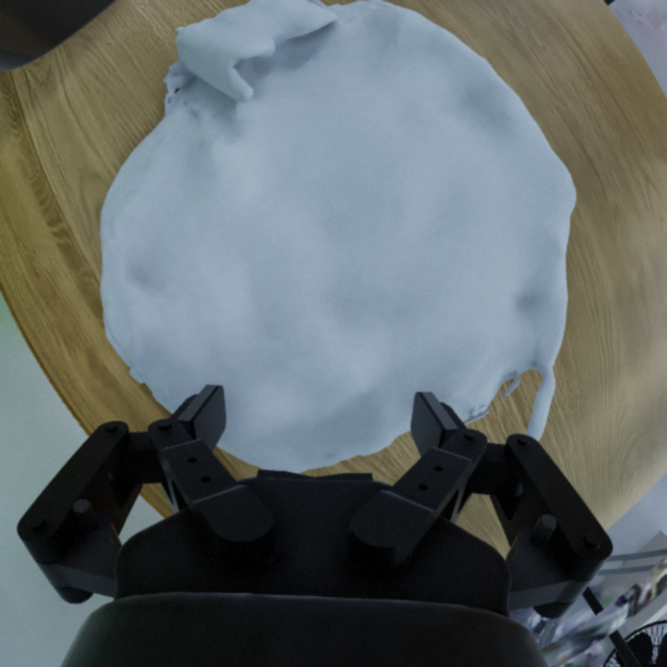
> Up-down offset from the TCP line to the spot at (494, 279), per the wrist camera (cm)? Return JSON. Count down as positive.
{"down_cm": -5.6}
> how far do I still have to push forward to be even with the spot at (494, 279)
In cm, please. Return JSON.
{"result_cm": 3.5}
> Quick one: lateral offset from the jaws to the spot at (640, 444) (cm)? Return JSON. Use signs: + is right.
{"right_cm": 36.9}
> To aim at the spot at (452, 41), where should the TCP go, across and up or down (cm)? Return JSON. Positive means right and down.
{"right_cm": 7.6, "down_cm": -19.9}
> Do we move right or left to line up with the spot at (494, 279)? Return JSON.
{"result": "right"}
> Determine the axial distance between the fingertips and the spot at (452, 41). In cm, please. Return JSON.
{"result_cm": 2.6}
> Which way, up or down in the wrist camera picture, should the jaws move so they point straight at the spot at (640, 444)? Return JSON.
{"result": "down"}
